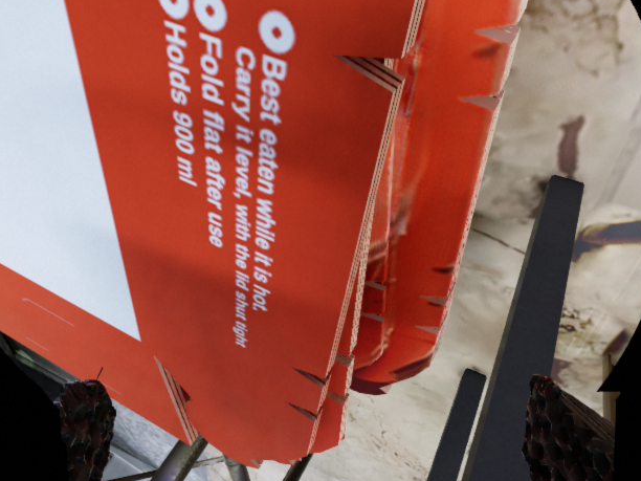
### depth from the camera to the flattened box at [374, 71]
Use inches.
Maybe 3.3 inches.

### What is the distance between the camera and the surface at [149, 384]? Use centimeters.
About 20.7 centimeters from the camera.

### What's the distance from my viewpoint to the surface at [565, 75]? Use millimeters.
Around 601 millimeters.

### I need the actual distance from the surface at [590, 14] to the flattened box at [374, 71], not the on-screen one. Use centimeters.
roughly 59.4 centimeters

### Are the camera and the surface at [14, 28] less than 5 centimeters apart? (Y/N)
N

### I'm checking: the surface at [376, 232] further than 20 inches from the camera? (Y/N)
N

